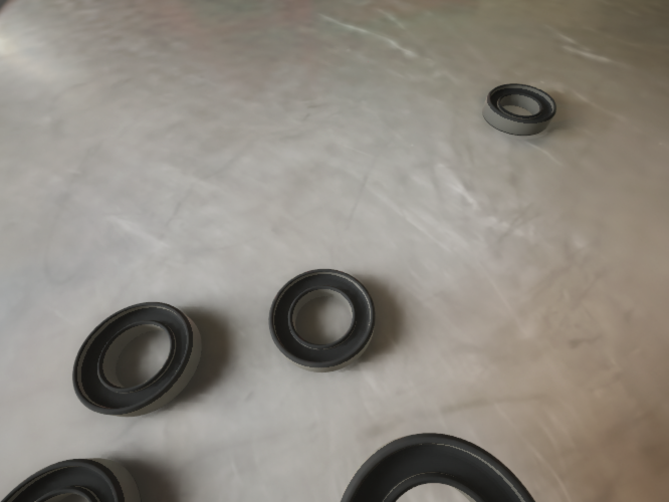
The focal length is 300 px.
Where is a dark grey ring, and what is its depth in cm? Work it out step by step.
Location: (282, 319)
Opposite edges: (268, 320), (374, 320)
Span in pixels = 374 - 268 = 106 px
Real span: about 7.2 cm
Distance from the camera = focal length * real span / span in pixels = 300 * 7.2 / 106 = 20.4 cm
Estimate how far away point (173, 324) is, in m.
0.209
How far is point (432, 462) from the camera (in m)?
0.112
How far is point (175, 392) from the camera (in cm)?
19.1
